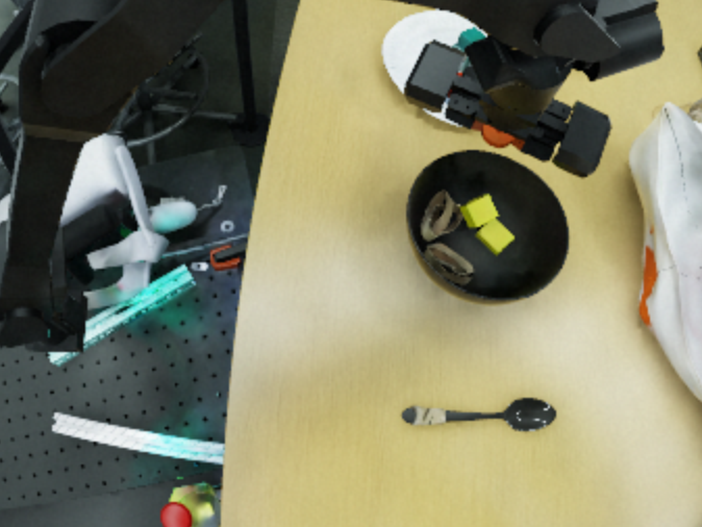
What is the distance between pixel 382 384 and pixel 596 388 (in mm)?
232

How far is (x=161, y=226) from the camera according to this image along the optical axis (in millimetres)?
612

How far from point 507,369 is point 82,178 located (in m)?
0.495

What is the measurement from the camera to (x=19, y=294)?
33.8 centimetres

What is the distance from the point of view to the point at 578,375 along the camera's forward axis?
0.494 metres

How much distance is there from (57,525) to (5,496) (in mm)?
81

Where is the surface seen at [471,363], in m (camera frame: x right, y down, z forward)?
(0.120, 0.102, 0.495)

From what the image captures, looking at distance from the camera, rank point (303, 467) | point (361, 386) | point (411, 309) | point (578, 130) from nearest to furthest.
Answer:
point (578, 130)
point (303, 467)
point (361, 386)
point (411, 309)

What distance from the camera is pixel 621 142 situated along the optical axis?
0.630 metres

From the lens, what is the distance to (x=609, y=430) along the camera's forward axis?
47.1 cm

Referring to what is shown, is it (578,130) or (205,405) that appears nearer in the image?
(578,130)

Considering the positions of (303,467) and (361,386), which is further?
(361,386)

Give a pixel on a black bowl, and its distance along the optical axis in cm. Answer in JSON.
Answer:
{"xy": [503, 278], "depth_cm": 52.6}

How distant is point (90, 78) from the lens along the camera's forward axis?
18.4 centimetres

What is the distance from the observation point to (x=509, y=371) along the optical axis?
49.3 centimetres

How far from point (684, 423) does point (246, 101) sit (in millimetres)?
1389

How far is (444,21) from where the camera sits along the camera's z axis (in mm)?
675

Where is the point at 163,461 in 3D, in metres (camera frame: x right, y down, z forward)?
(-0.235, 0.243, 0.569)
